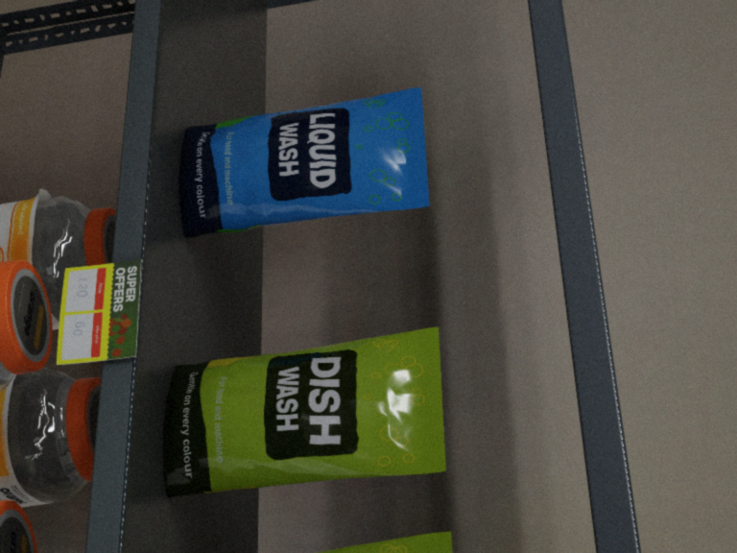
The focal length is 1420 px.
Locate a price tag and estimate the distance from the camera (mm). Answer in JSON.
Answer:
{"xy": [109, 318], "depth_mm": 1210}

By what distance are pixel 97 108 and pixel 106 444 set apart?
1.369 metres

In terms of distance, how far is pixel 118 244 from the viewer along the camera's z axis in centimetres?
126.0

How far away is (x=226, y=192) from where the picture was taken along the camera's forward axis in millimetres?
1365

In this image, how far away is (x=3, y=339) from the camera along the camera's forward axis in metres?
1.309

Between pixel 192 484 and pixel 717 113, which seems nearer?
pixel 192 484

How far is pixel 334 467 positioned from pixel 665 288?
92.8cm

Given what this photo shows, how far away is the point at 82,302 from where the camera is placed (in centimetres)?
122.4

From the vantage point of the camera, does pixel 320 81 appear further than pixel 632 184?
Yes

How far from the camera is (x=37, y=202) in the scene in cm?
166.0

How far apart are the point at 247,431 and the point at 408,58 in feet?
4.084

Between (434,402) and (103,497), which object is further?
(434,402)

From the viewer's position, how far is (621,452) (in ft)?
3.411

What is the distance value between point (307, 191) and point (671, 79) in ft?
3.333

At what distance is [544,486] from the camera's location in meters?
1.865

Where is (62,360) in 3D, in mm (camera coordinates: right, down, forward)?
(-256, 70, 1195)

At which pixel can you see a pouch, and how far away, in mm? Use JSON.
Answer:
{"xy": [382, 174], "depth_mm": 1362}

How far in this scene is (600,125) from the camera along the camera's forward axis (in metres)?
2.177

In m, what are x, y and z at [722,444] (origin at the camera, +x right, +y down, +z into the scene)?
(0.458, 0.218, 1.845)
